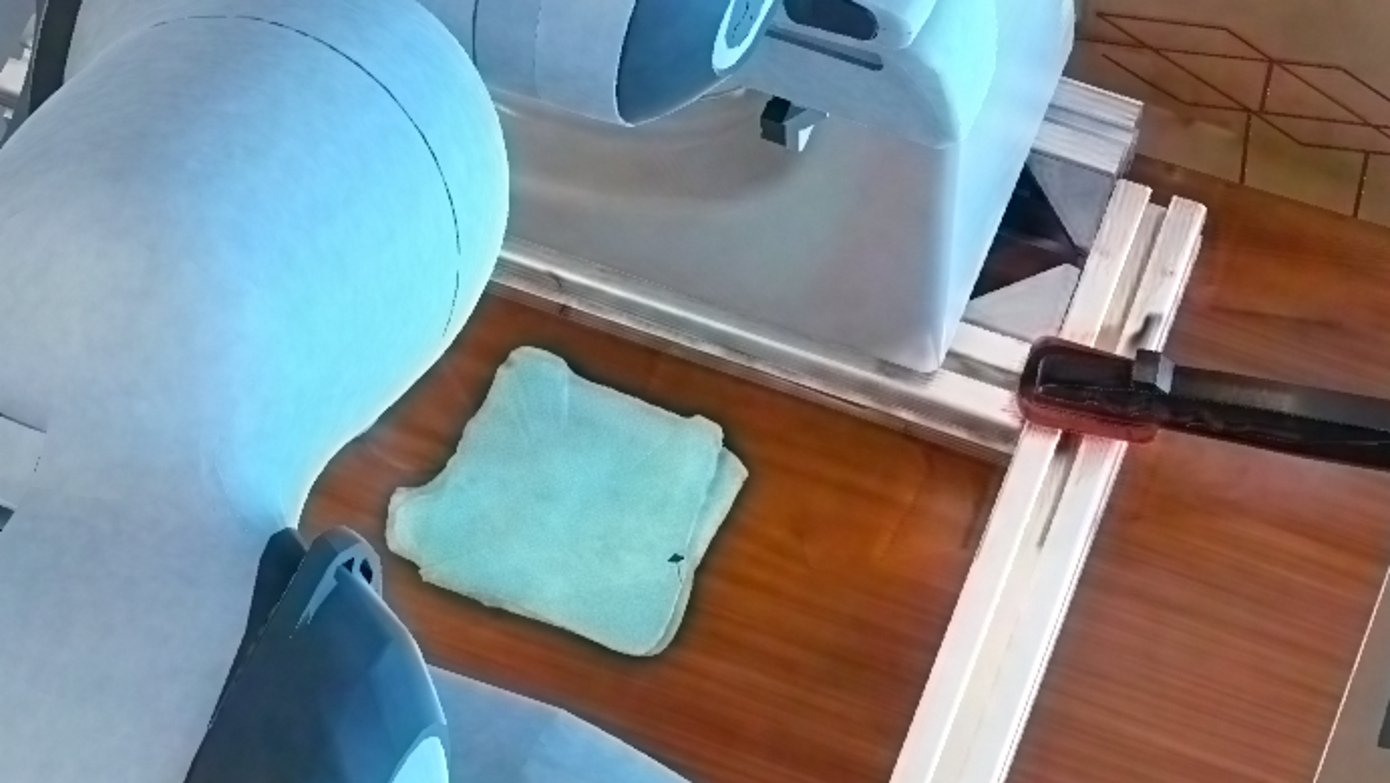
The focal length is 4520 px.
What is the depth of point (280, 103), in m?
1.052
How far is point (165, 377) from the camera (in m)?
1.003
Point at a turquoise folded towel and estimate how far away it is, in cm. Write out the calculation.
Location: (626, 520)
Edge pixels: (454, 453), (701, 557)
Span in the image = √((701 - 454)² + (557 - 453)²) = 268 px
Physical span ≈ 11.0 cm
Depth = focal length · physical span / span in the image = 4520 · 11.0 / 268 = 185.5 cm
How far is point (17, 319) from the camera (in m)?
1.003
